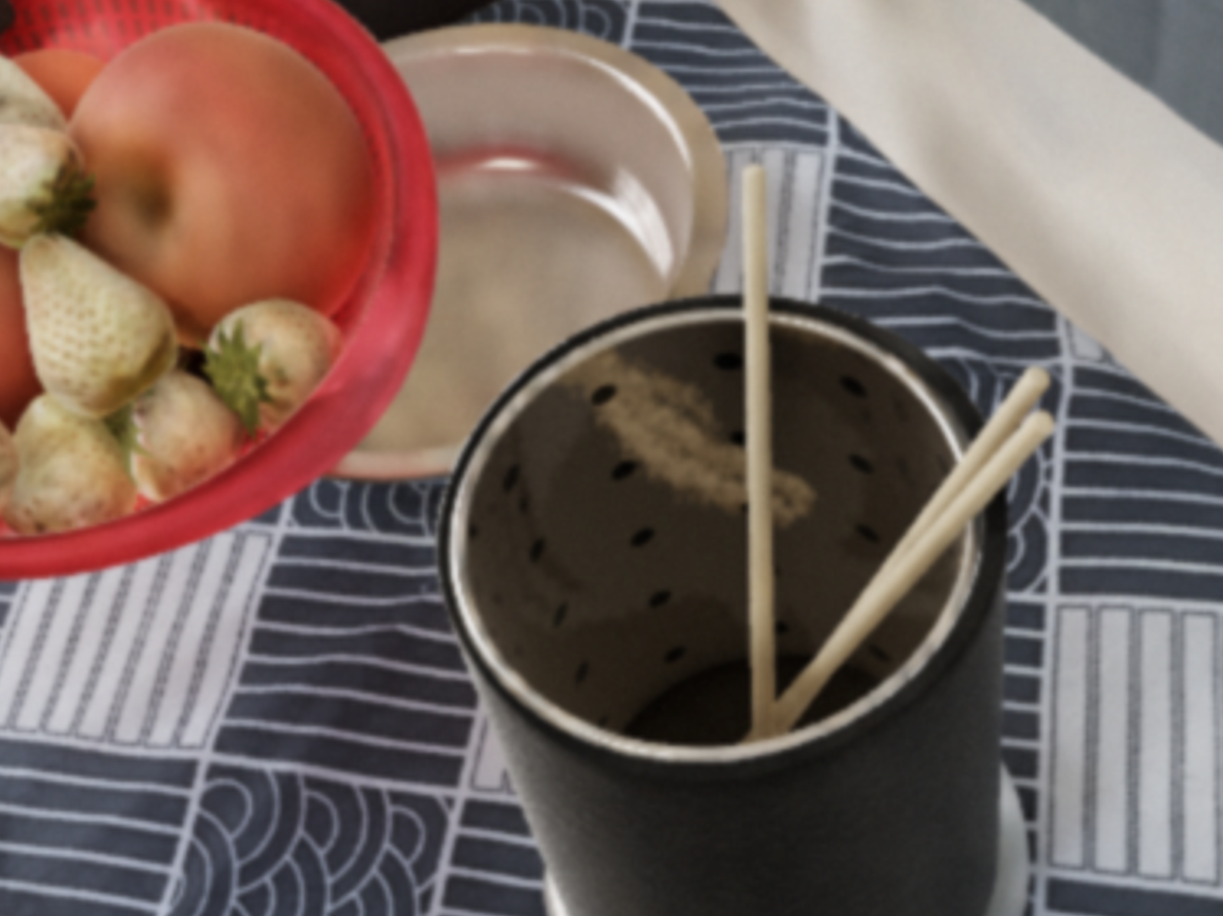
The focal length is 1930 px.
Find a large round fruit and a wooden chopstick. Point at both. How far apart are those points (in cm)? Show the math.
Large round fruit: pixel (237, 224), depth ≈ 43.9 cm
Wooden chopstick: pixel (757, 479), depth ≈ 40.4 cm
Difference across the image ≈ 12.7 cm
Depth difference = 43.9 − 40.4 = 3.5 cm
Distance = √(difference across the image² + depth difference²) = √(12.7² + 3.5²) = 13.2 cm
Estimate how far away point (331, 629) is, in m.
0.560
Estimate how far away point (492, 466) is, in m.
0.390
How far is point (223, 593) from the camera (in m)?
0.574
